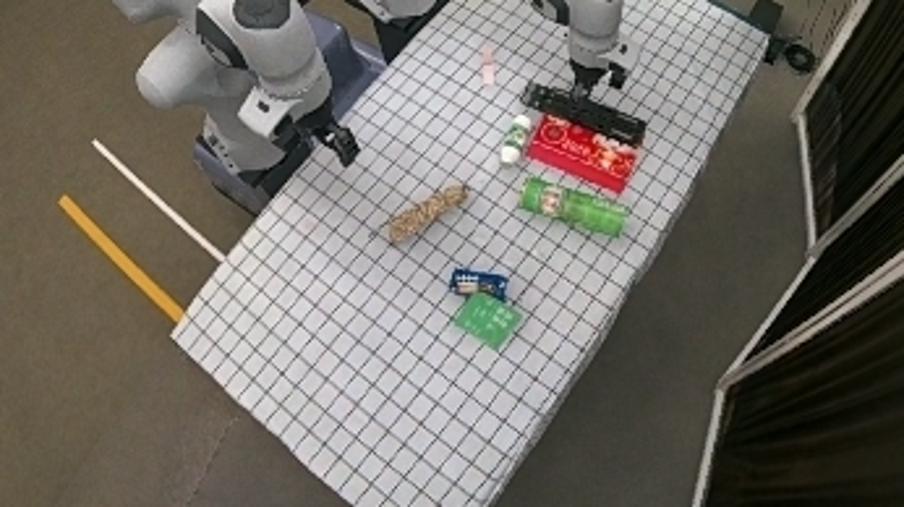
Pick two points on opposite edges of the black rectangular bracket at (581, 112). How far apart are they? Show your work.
Physical size ≈ 26.3 cm
Edges: (525, 90), (642, 136)
Apparent size = √((642 − 525)² + (136 − 90)²) = 126 px
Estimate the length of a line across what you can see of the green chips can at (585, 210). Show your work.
Physical size ≈ 20.1 cm
Edges: (520, 190), (624, 223)
Apparent size = √((624 − 520)² + (223 − 190)²) = 109 px
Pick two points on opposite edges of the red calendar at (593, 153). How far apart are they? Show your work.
Physical size ≈ 20.6 cm
Edges: (538, 130), (632, 169)
Apparent size = √((632 − 538)² + (169 − 130)²) = 102 px
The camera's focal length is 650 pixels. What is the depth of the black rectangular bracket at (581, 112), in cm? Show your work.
Depth = focal length × physical size ÷ apparent size = 650 × 26.3 ÷ 126 = 135.7 cm
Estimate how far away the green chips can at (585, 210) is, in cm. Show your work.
Depth = focal length × physical size ÷ apparent size = 650 × 20.1 ÷ 109 = 119.9 cm
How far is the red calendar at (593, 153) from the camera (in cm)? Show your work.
Depth = focal length × physical size ÷ apparent size = 650 × 20.6 ÷ 102 = 131.3 cm
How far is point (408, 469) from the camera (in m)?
1.087
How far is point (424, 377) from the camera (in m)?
1.151
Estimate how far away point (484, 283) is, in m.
1.190
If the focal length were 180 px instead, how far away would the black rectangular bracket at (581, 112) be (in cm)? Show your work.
Depth = focal length × physical size ÷ apparent size = 180 × 26.3 ÷ 126 = 37.6 cm
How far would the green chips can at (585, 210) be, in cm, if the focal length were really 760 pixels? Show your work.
Depth = focal length × physical size ÷ apparent size = 760 × 20.1 ÷ 109 = 140.1 cm
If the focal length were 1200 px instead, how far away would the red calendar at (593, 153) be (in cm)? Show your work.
Depth = focal length × physical size ÷ apparent size = 1200 × 20.6 ÷ 102 = 242.4 cm
